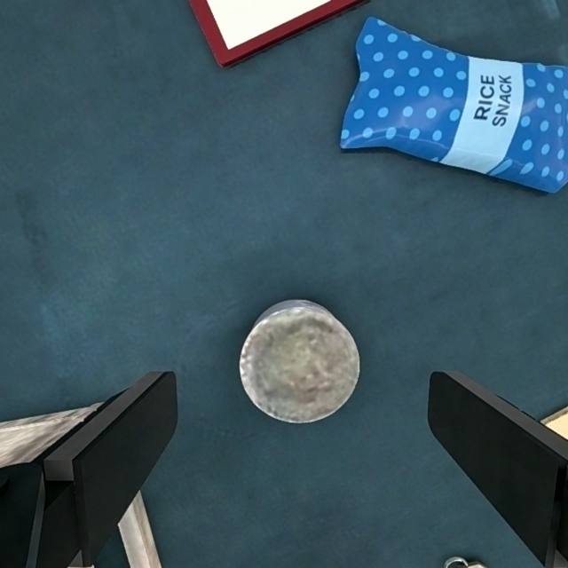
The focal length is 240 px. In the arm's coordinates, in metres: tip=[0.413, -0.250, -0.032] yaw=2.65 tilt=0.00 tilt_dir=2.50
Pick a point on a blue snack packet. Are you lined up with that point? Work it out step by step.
Blue snack packet: pixel (492, 119)
Spot straight below the gripper: (296, 355)
Gap right in the picture: about 0.094 m
Gap up in the picture: about 0.113 m
Picture right, in the arm's axes = (cos(yaw), sin(yaw)) = (cos(2.65), sin(2.65)) = (-0.882, 0.472)
Picture up, in the arm's axes = (-sin(yaw), cos(yaw)) = (-0.472, -0.882)
Move = gap right * picture right + gap up * picture up = 0.094 * (-0.882, 0.472) + 0.113 * (-0.472, -0.882) = (-0.136, -0.055) m
Goal = tip + move = (0.413, -0.250) + (-0.136, -0.055) = (0.277, -0.305) m
Distance to move = sqrt((-0.136)^2 + (-0.055)^2) = 0.147 m
Lined up (within 0.02 m)? 0.147 >= 0.02, so no
